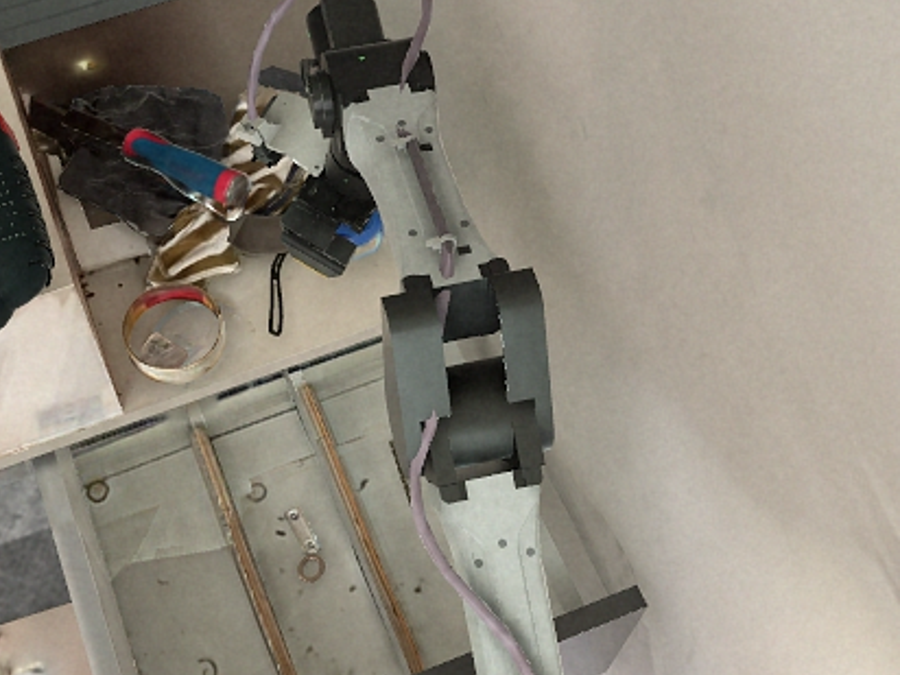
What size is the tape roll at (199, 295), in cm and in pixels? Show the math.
Real size ≈ 9.0 cm
Edges: (122, 333), (225, 333)
Apparent size = 225 - 122 = 103 px
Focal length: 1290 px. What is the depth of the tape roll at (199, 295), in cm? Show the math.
Depth = focal length * real size / apparent size = 1290 * 9.0 / 103 = 112.7 cm
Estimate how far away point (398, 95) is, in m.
0.855
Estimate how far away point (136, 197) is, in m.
1.144
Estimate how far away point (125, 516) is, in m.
1.232
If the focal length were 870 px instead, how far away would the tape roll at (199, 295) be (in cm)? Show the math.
Depth = focal length * real size / apparent size = 870 * 9.0 / 103 = 76.0 cm
